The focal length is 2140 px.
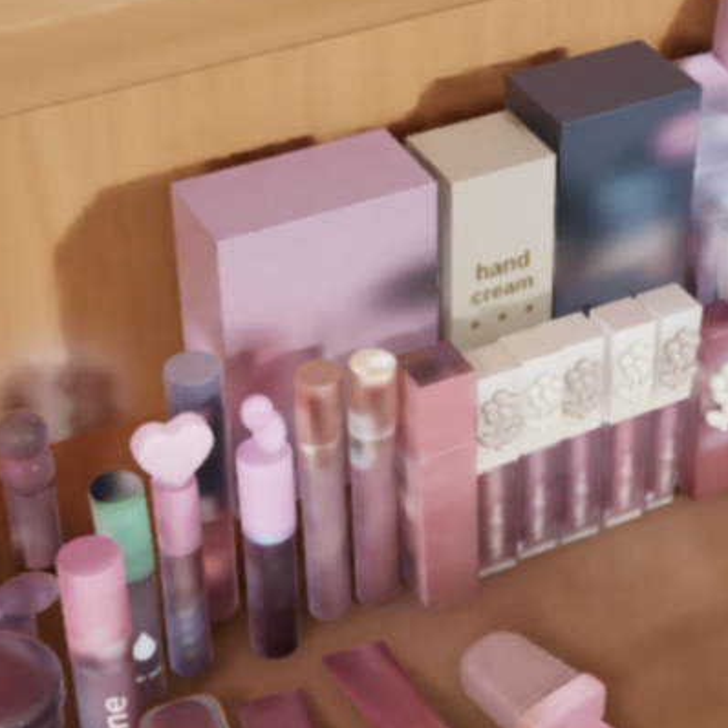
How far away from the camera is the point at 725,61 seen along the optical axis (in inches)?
35.35

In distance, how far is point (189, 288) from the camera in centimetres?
80.5

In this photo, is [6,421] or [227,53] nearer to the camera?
[227,53]

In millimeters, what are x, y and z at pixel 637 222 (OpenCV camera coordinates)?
(108, -56, 843)

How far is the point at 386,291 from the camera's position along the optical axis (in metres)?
0.804

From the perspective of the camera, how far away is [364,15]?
0.456 metres

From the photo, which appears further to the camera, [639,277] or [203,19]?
[639,277]

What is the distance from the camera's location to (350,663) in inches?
30.15

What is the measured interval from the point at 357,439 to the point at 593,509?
0.386 feet

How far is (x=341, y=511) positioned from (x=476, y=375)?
6.9cm

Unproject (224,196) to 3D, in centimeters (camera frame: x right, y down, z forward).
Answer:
(-5.1, -6.1, 78.1)

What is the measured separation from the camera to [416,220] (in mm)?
791

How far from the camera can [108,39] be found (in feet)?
1.416

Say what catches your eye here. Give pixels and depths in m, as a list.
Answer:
- gloss (86,571): 0.676 m

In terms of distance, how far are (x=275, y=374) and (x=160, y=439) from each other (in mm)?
108

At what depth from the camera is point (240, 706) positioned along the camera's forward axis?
753 mm

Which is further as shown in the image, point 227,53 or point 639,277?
point 639,277

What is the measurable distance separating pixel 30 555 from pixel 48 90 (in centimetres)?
40.3
